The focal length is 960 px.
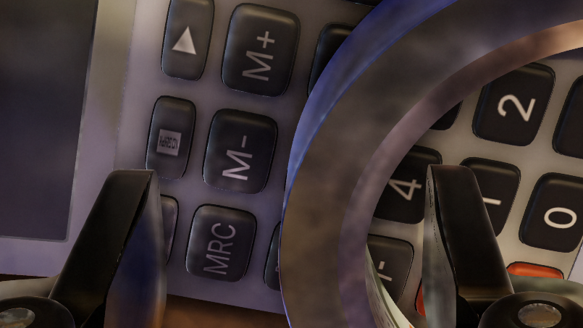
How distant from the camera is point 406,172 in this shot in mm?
159

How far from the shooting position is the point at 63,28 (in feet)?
0.490

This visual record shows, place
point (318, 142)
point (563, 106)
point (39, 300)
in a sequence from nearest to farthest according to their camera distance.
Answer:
point (39, 300) → point (318, 142) → point (563, 106)

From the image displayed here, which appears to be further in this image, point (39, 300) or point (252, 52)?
point (252, 52)

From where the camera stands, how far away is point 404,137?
0.130m

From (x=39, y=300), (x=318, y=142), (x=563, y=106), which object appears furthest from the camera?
(x=563, y=106)

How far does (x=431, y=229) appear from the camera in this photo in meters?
0.129

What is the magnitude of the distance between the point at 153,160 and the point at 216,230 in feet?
0.053

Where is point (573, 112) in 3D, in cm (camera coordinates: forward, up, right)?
(15.3, 0.8, 4.5)

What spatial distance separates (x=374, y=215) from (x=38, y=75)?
5.9cm

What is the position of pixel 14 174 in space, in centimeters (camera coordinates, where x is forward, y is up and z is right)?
(16.0, -0.2, -4.5)

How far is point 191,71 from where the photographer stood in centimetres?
15.2

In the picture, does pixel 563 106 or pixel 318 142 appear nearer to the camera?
pixel 318 142

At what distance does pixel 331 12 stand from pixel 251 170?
0.029 metres

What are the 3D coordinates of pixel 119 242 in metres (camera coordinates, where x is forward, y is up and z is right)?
(0.118, -0.009, -0.021)

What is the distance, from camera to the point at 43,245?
0.167 metres

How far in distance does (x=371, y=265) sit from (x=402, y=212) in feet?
0.034

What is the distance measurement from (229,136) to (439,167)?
0.038 m

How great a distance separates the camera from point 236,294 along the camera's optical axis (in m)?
0.172

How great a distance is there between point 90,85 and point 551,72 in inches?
2.88

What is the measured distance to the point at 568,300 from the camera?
9.8 centimetres

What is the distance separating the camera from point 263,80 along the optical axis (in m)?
0.152
